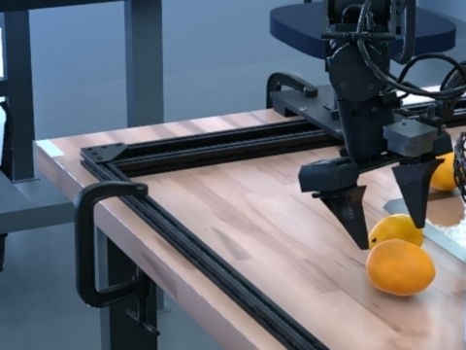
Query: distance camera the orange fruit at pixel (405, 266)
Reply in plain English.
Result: I'd say 5.0 ft.
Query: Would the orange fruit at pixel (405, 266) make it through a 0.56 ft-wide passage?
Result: yes
